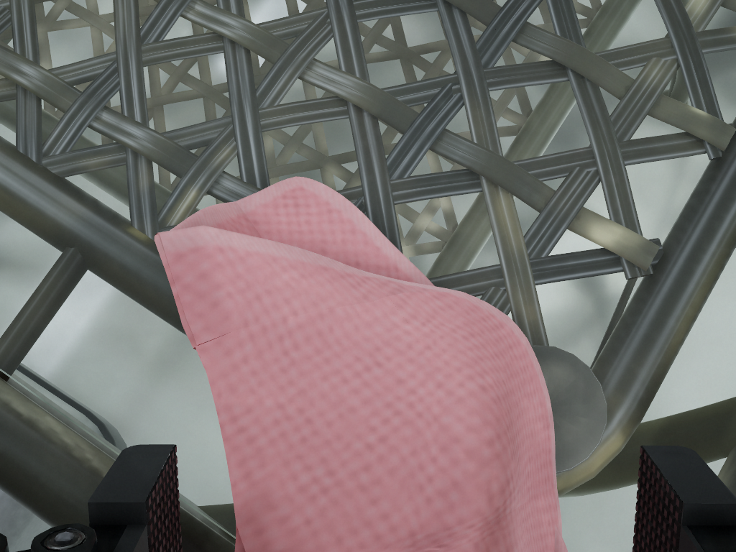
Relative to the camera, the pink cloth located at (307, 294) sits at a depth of 16.4 cm.
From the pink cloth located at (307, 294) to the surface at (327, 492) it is 4.0 cm.
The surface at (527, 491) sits 16.9 cm from the camera.
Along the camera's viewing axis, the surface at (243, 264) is 16.3 cm out.
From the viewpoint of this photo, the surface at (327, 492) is 14.1 cm away.
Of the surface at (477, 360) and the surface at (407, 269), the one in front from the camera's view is the surface at (477, 360).
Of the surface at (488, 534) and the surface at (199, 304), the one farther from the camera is the surface at (199, 304).
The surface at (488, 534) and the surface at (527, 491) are 3.3 cm apart.
